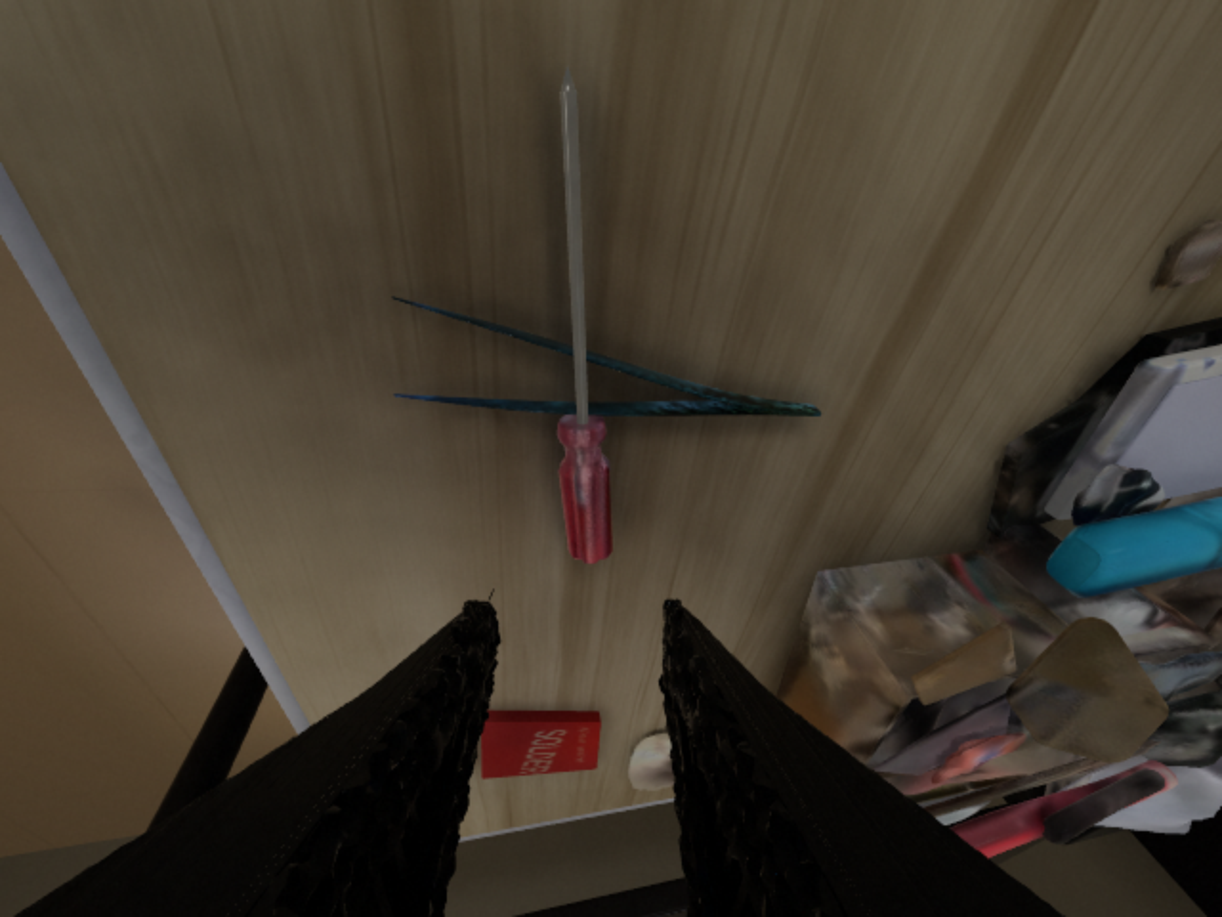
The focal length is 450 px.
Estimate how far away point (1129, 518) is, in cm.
15.4
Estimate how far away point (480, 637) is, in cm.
8.4
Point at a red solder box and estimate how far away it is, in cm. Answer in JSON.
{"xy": [564, 751], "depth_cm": 24.1}
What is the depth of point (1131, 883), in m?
1.050
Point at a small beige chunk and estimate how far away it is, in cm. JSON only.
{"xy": [1194, 245], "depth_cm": 13.4}
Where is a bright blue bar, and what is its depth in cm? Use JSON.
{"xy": [1131, 537], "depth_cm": 14.7}
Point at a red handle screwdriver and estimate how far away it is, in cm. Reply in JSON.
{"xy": [585, 438], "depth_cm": 11.9}
